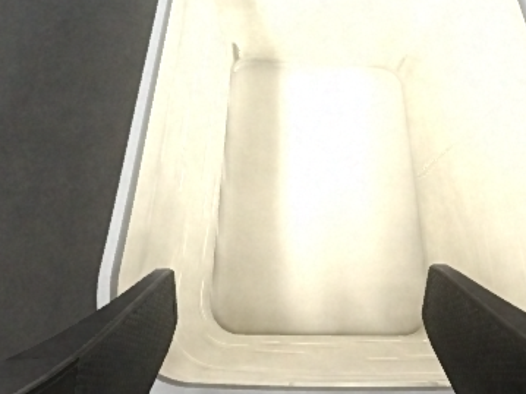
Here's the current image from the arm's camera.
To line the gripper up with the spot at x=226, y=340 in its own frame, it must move 136 millimeters down.
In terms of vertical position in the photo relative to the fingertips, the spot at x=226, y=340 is further down.
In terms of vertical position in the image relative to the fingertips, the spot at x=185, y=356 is further down.
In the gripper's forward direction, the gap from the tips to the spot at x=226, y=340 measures 131 millimeters.
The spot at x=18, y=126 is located 429 millimeters from the end effector's fingertips.
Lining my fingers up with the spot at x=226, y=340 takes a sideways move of 53 millimeters left.
